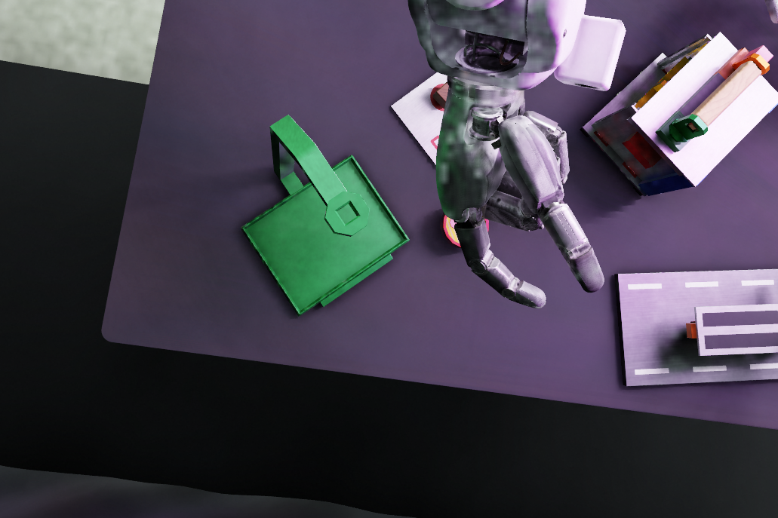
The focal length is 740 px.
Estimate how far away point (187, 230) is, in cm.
72.5
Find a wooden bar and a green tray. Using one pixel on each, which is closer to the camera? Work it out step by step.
Wooden bar: at (735, 81), depth ≈ 64.7 cm
Green tray: at (324, 251), depth ≈ 73.3 cm
Compare the depths: 64.7 < 73.3
Closer: wooden bar
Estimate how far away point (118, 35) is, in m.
1.511
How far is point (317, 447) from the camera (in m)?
1.432
